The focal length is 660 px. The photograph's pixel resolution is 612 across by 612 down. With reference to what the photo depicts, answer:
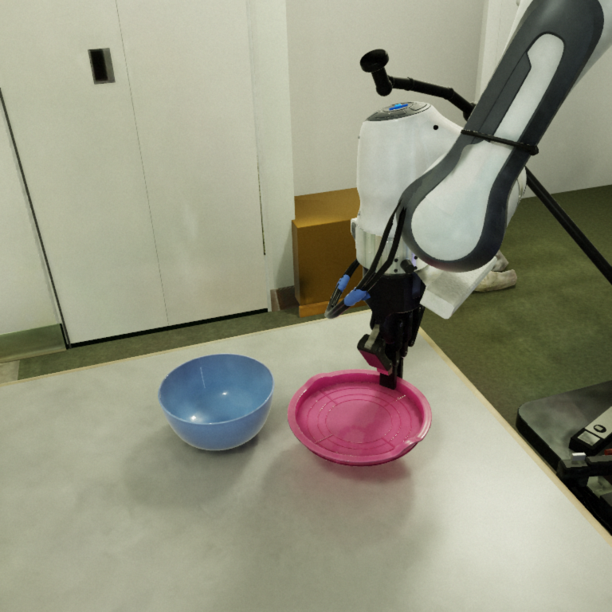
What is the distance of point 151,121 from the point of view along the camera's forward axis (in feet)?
7.047

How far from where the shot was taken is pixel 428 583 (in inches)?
26.25

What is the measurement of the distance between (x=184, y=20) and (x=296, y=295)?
1070mm

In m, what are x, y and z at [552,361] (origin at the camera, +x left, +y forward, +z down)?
(-0.857, 2.277, 0.192)

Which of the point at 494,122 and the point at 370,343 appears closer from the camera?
the point at 494,122

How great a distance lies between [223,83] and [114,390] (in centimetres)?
147.0

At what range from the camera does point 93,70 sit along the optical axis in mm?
2023

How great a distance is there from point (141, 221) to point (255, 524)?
172.9cm

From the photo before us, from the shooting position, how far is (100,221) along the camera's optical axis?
225.5 centimetres

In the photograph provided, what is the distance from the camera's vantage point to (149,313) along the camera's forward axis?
2477mm

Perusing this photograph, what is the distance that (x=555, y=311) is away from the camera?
2565 millimetres

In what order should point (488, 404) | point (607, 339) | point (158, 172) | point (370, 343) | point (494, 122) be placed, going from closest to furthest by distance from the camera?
point (494, 122) < point (370, 343) < point (488, 404) < point (158, 172) < point (607, 339)

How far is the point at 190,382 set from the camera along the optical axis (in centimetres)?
90.0

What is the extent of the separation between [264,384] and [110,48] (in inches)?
60.50

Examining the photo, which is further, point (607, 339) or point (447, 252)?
point (607, 339)

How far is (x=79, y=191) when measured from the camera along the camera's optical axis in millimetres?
2185

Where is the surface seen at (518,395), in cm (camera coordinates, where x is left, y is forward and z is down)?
(-68.7, 212.0, 29.0)

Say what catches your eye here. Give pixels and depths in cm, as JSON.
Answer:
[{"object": "pink plate", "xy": [327, 403], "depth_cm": 83.9}, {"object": "blue bowl", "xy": [221, 413], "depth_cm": 90.0}]
